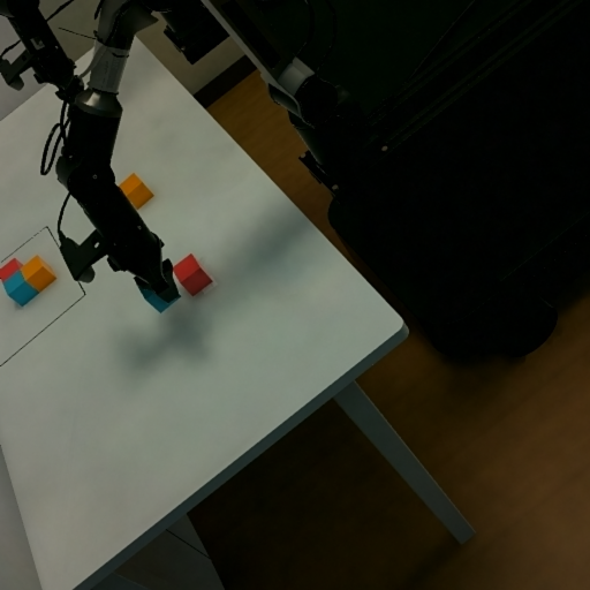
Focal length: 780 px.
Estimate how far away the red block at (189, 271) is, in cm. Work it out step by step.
Actual size: about 5.6 cm
Endpoints: (181, 260), (202, 289)
Apparent size = sqrt((202 - 181)^2 + (289 - 260)^2) = 36 px
Distance from the camera = focal length * actual size / apparent size = 780 * 5.6 / 36 = 121.3 cm
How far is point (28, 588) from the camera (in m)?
1.008
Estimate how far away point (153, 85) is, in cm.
162.6
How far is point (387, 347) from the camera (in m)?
1.029
